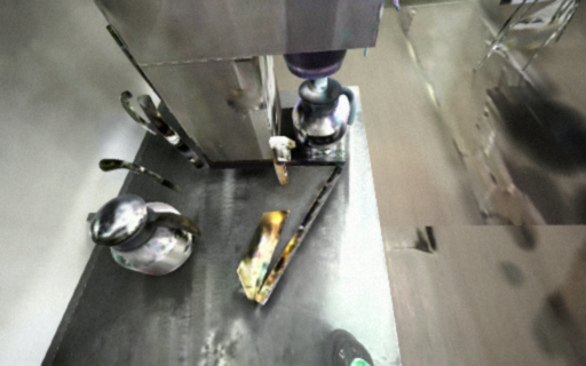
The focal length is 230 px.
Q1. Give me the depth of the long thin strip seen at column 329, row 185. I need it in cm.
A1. about 64.4 cm

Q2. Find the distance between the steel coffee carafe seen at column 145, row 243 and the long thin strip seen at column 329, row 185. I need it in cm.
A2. about 45.4 cm

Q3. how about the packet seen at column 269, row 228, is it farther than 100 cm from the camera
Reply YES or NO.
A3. NO

